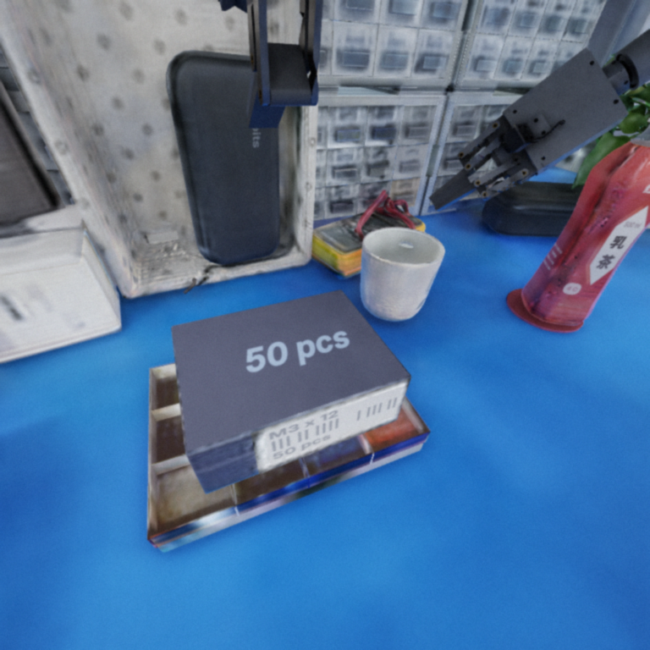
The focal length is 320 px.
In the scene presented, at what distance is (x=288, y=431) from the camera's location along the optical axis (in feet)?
0.609

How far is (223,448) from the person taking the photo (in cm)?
17.1

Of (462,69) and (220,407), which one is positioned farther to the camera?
(462,69)

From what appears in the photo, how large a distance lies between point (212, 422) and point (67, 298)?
8.82 inches

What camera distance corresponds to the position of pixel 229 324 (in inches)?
9.33

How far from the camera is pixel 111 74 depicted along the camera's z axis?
312mm

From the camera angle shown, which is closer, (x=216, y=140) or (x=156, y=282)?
(x=216, y=140)

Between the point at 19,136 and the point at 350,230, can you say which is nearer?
the point at 19,136

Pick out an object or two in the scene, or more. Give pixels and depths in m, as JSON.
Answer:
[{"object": "dark box", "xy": [305, 382], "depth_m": 0.199}, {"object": "clear compartment box", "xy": [180, 508], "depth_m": 0.187}, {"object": "white cup", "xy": [400, 289], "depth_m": 0.327}, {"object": "black case", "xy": [235, 151], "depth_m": 0.334}]

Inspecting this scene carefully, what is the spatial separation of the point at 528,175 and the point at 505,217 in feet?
0.439

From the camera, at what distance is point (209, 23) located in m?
0.317

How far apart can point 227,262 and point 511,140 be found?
382 millimetres

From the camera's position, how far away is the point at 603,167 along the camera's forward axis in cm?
29.6

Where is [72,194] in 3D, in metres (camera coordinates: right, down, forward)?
(-0.233, -0.120, 0.293)

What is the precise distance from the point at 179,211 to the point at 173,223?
0.067ft

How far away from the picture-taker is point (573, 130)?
1.240 ft

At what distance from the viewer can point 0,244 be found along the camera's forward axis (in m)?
0.292

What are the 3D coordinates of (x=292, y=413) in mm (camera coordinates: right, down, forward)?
(-19, 51, 182)
